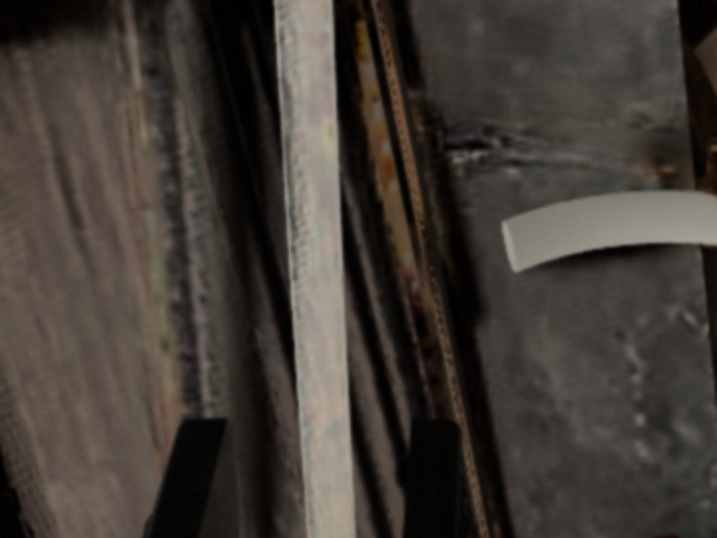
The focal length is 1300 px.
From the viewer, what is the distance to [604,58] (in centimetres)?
19.0

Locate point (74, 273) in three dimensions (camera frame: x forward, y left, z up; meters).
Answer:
(0.201, 0.043, -0.001)

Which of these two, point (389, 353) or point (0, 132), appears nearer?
point (0, 132)

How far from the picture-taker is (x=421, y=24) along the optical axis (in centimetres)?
19.0

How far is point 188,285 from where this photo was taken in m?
0.201

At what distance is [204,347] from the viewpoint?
0.674 feet

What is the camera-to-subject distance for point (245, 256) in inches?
7.95

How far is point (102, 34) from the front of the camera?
7.22 inches

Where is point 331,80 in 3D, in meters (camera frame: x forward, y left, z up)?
(0.180, 0.004, 0.026)

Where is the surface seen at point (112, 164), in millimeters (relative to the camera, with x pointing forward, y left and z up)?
(192, 36, 15)

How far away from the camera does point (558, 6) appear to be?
7.38 inches

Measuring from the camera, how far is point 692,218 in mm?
187

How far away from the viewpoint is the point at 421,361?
0.728 ft

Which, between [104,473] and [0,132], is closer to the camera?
[0,132]

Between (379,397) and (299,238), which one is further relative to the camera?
(379,397)

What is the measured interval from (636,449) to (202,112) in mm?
93

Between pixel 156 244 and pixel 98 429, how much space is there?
3.6 centimetres

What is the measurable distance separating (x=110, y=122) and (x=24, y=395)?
0.050 meters

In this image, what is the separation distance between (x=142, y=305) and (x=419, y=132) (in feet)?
0.165

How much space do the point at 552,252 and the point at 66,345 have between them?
3.07 inches
